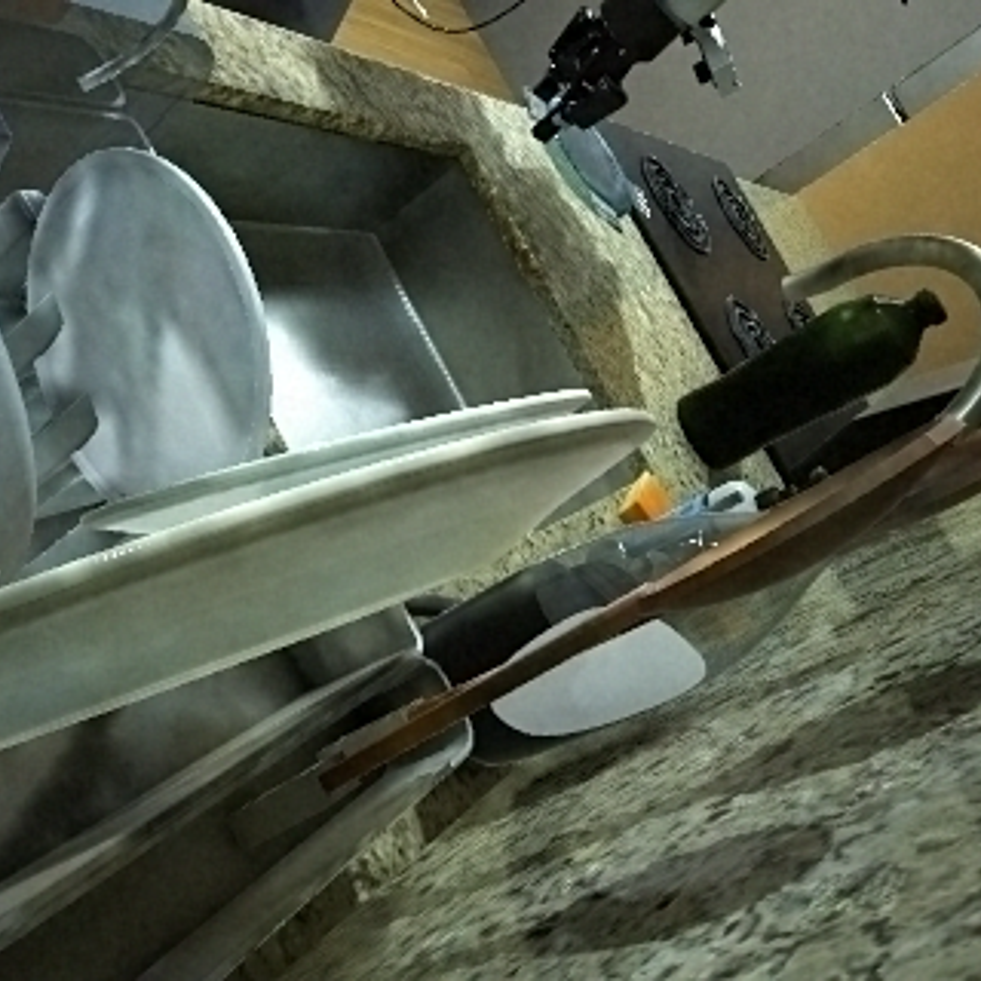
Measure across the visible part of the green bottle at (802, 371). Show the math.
True span ≈ 9.6 cm
Edges: (784, 335), (826, 416)
Span in pixels = √((826 − 784)² + (416 − 335)²) = 91 px
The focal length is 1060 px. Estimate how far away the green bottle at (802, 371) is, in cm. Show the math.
Distance = focal length × true span ÷ span in pixels = 1060 × 9.6 ÷ 91 = 111.8 cm
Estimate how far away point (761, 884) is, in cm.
28.6
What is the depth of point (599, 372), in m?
1.076
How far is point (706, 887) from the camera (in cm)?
30.4
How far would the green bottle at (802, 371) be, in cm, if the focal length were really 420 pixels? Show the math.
Distance = focal length × true span ÷ span in pixels = 420 × 9.6 ÷ 91 = 44.3 cm
